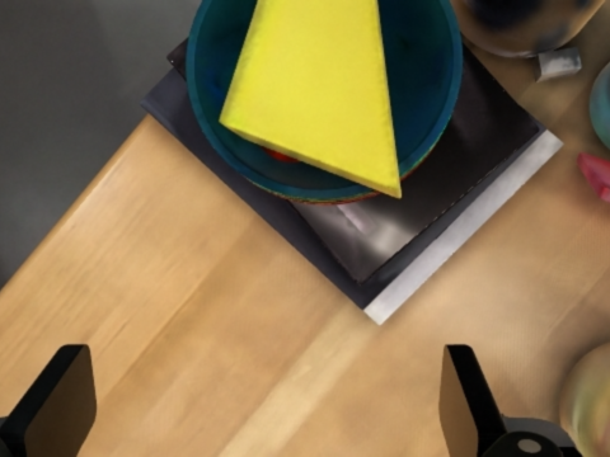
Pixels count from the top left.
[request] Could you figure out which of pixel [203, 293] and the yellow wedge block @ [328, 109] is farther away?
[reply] pixel [203, 293]
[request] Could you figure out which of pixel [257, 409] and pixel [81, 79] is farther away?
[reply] pixel [81, 79]
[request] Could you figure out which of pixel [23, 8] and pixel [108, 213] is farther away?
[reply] pixel [23, 8]
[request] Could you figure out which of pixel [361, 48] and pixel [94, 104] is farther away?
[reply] pixel [94, 104]
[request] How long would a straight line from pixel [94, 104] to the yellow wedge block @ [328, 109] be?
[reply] ~1.364 m
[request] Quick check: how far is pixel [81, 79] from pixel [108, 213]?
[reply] ~1.196 m
